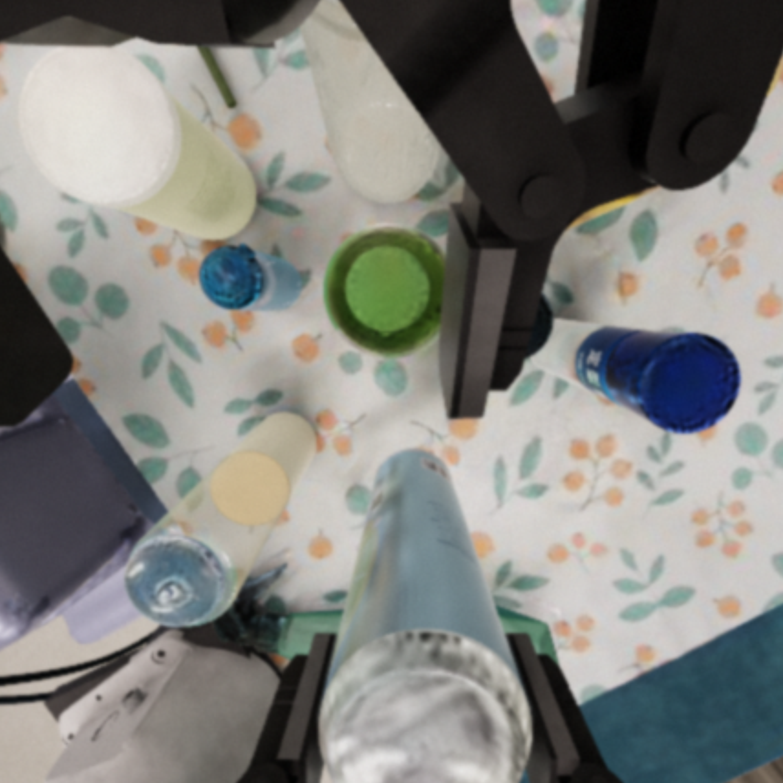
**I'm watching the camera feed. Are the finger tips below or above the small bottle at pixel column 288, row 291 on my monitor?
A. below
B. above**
A

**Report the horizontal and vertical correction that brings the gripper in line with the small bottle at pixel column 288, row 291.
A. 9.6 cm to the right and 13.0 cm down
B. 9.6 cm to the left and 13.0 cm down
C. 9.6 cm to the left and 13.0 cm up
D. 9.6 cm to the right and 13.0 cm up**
C

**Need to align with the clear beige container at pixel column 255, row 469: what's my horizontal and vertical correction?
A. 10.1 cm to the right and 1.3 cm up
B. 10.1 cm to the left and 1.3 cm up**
B

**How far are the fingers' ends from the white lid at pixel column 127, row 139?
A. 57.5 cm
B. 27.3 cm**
B

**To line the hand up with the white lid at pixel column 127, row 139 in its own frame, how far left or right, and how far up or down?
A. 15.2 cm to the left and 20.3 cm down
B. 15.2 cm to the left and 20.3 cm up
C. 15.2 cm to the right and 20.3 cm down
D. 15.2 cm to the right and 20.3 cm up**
B

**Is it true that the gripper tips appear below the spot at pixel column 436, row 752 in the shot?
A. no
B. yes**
A

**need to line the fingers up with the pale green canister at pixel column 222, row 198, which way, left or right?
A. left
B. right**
A

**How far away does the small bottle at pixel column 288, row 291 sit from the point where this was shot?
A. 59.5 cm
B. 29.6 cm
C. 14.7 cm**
B

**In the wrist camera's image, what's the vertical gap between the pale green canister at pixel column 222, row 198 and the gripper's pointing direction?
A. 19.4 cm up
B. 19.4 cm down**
A

